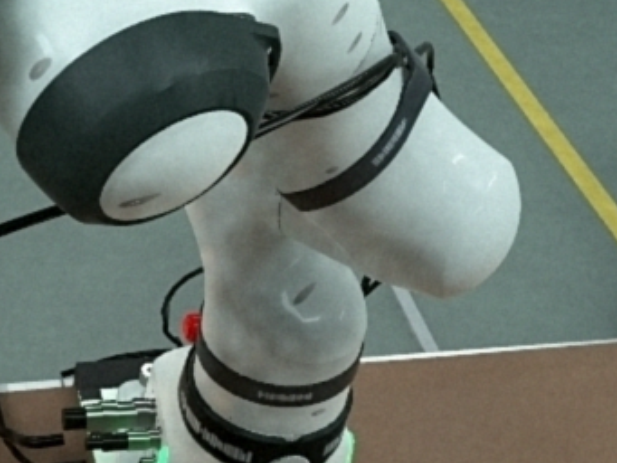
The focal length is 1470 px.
Of point <598, 377> and point <185, 98>, which one is farther from the camera?
Answer: point <598, 377>
How far is point <42, 362> from where the picture was taken? I need it in cm. Number only.
Answer: 234
Checking: how far is point <62, 82> from my camera right now? I need it in cm. Number only.
Answer: 56
